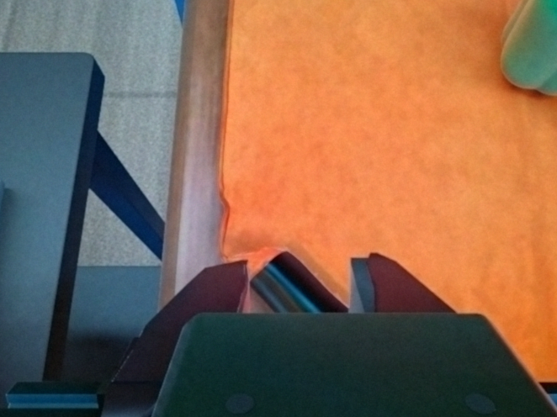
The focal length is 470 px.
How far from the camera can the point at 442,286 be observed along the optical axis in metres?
0.18

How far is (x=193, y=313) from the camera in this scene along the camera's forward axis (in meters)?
0.08

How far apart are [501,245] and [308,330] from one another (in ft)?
0.57

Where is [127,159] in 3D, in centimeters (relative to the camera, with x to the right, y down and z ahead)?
(-33.9, -11.0, 105.4)

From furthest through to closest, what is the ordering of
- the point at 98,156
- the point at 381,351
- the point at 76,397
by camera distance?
the point at 98,156
the point at 76,397
the point at 381,351

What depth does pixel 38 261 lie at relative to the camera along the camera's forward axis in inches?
10.15

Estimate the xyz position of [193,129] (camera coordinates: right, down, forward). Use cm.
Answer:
(-3.8, -3.5, 21.0)

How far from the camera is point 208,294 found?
0.09 metres

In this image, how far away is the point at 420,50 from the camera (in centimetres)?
22.1

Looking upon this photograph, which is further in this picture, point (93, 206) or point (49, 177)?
point (93, 206)

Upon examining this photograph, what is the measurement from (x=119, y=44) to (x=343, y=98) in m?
1.10

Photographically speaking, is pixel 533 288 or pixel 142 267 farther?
pixel 142 267

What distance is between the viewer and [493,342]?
0.04 meters

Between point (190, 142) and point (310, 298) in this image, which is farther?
point (190, 142)

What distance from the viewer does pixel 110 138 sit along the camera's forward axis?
107.3cm

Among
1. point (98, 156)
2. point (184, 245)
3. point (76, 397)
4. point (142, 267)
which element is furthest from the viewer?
point (142, 267)

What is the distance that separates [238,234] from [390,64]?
0.357 ft

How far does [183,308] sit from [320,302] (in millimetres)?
93

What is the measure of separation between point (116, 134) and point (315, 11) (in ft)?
3.06

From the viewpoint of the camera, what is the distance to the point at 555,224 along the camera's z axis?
0.19 metres

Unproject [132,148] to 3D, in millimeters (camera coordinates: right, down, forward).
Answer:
(-331, -136, 1063)

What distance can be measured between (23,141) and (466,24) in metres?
0.26

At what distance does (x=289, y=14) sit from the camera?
23.0 cm
